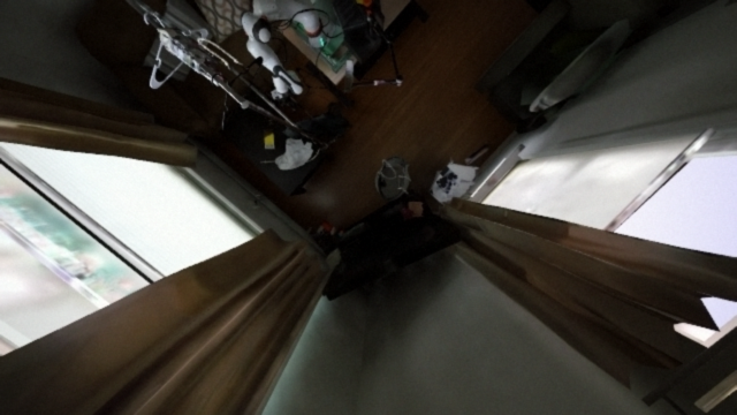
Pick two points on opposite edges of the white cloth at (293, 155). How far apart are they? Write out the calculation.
Real size ≈ 29.8 cm
Edges: (286, 169), (302, 141)
Size in the image = √((302 - 286)² + (169 - 141)²) = 32 px
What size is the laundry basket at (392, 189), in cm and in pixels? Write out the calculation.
Real size ≈ 40.7 cm
Edges: (389, 158), (395, 199)
Size in the image = √((395 - 389)² + (199 - 158)²) = 41 px
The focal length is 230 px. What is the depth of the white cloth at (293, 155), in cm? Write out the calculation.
Depth = focal length · real size / size in the image = 230 · 29.8 / 32 = 214.2 cm
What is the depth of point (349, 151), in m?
2.570
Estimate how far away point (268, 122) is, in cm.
213.5
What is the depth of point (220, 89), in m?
2.111
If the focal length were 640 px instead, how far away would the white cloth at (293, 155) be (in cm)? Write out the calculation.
Depth = focal length · real size / size in the image = 640 · 29.8 / 32 = 596.0 cm
